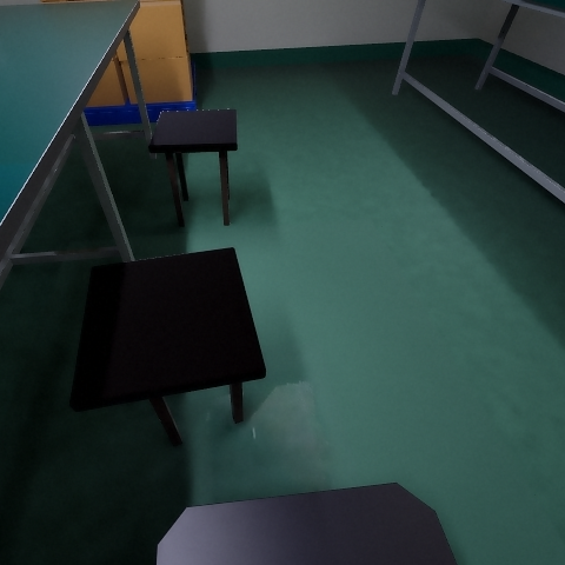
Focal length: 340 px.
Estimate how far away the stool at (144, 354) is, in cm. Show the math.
Physical size ~ 37.7 cm
Edges: (75, 364), (258, 339)
Size in the image = sqrt((258 - 75)**2 + (364 - 339)**2) = 185 px
Distance from the camera = focal length * physical size / size in the image = 340 * 37.7 / 185 = 69.3 cm
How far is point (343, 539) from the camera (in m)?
0.706
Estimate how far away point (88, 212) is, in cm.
192.1
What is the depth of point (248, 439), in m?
1.073
